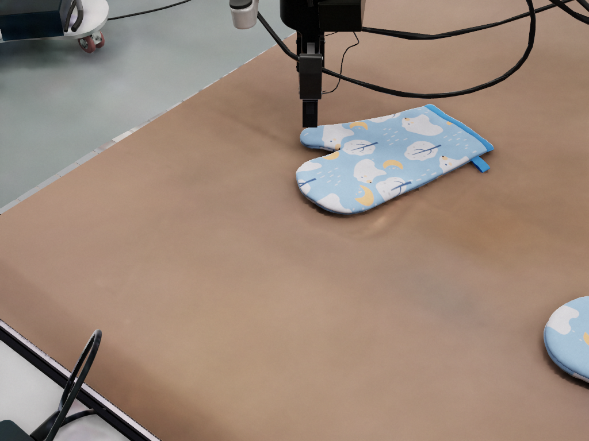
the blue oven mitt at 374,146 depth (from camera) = 1.20 m
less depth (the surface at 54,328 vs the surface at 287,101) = the surface at 54,328
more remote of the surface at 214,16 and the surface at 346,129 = the surface at 214,16
